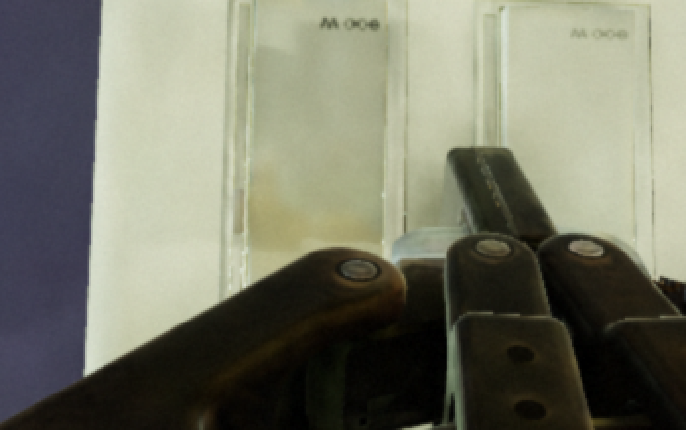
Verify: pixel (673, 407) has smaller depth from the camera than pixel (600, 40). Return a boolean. True
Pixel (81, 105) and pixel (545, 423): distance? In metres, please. 0.121 meters
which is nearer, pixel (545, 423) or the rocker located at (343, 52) Pixel (545, 423)
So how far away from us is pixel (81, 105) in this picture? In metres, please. 0.181 meters
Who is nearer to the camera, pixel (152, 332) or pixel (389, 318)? Pixel (389, 318)
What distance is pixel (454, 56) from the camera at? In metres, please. 0.183 meters
